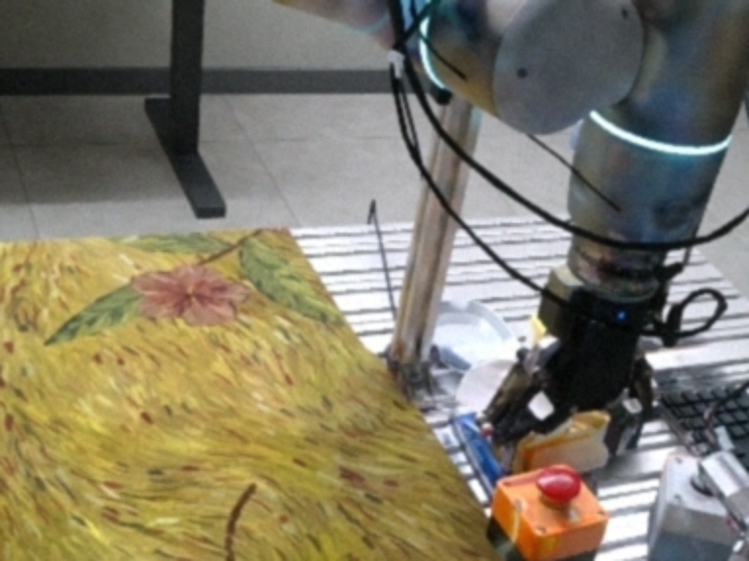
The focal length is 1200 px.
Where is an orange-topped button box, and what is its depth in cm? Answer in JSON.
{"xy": [540, 522], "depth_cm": 100.5}
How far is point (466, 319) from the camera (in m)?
1.33
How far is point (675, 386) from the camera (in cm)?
132.6
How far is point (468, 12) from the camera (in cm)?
68.9
